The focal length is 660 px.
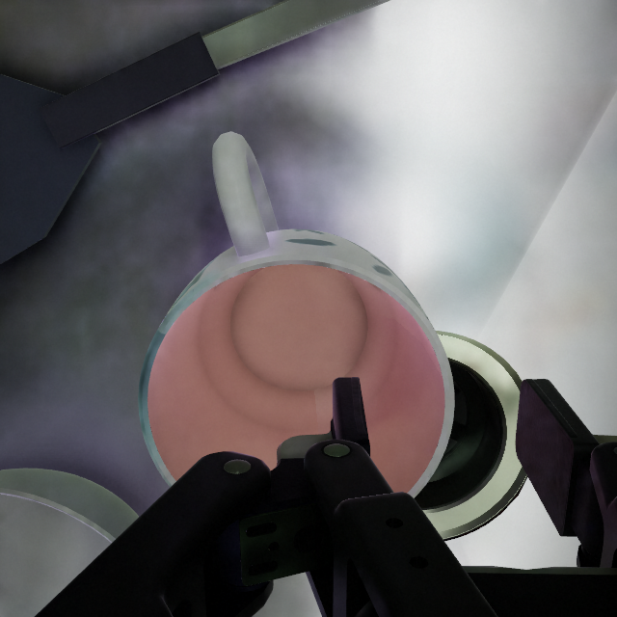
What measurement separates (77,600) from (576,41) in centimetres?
26.1

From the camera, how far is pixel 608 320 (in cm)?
28.6

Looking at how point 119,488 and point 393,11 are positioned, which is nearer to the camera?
point 393,11

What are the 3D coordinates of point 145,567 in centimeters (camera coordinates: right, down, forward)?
(-2.3, 3.6, 9.2)

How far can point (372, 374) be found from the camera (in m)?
0.282

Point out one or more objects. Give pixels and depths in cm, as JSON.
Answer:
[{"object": "dark grey spatula", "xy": [53, 121], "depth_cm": 25.9}]

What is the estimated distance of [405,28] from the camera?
259 mm

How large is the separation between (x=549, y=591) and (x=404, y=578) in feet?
0.075

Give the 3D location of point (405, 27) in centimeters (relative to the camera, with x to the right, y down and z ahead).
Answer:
(3.8, -11.0, 25.9)

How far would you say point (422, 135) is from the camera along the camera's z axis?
0.886ft

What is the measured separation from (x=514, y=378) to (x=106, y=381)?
7.29 inches

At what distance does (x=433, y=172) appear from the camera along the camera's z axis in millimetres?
274

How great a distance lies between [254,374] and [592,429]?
15.5 cm

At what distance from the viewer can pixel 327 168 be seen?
0.902 feet

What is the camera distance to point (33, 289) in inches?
11.45

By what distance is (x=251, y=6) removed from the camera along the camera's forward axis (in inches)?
10.19

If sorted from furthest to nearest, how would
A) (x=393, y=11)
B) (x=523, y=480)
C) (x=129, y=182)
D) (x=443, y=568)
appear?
(x=523, y=480) → (x=129, y=182) → (x=393, y=11) → (x=443, y=568)

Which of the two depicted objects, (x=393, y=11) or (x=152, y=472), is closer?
(x=393, y=11)
